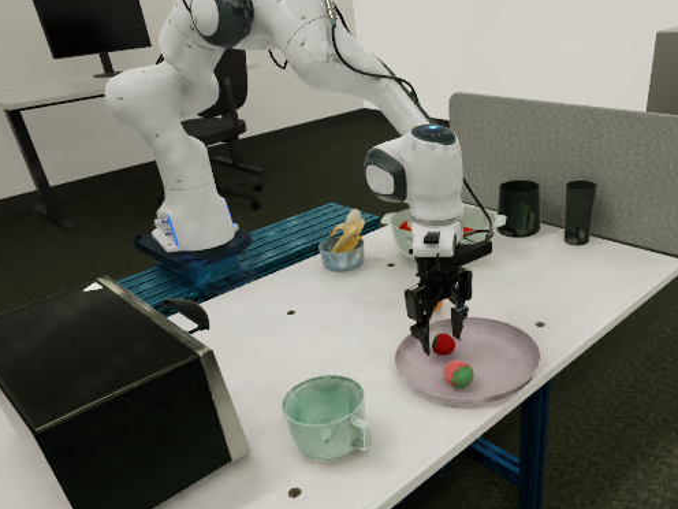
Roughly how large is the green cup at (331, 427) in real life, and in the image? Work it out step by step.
Physical size ~ 14.2 cm
Opposite edges: (315, 376), (341, 458)
Size in pixels = sqrt((341 - 315)**2 + (458 - 376)**2) = 86 px
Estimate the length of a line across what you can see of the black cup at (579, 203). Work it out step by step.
Physical size ~ 16.4 cm
Opposite edges: (576, 246), (581, 180)
Size in pixels = sqrt((581 - 576)**2 + (246 - 180)**2) = 66 px
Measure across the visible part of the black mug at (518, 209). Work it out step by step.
Physical size ~ 11.1 cm
Opposite edges: (497, 209), (539, 209)
Size in pixels = 539 - 497 = 42 px
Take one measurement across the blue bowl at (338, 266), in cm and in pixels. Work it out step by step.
Physical size ~ 11.0 cm
Opposite edges: (319, 253), (364, 253)
Size in pixels = 364 - 319 = 45 px
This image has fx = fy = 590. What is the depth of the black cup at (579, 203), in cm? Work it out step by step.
Distance = focal length * physical size / size in pixels = 590 * 16.4 / 66 = 146.6 cm
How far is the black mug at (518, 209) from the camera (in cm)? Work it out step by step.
Distance = focal length * physical size / size in pixels = 590 * 11.1 / 42 = 155.9 cm
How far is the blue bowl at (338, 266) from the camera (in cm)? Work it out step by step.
Distance = focal length * physical size / size in pixels = 590 * 11.0 / 45 = 144.2 cm
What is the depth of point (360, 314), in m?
1.284
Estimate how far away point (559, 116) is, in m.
1.501
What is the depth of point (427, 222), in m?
0.945
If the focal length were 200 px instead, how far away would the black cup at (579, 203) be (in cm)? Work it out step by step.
Distance = focal length * physical size / size in pixels = 200 * 16.4 / 66 = 49.7 cm
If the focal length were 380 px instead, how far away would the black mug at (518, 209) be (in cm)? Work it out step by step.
Distance = focal length * physical size / size in pixels = 380 * 11.1 / 42 = 100.4 cm
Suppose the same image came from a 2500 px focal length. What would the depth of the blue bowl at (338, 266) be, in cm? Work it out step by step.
Distance = focal length * physical size / size in pixels = 2500 * 11.0 / 45 = 611.1 cm
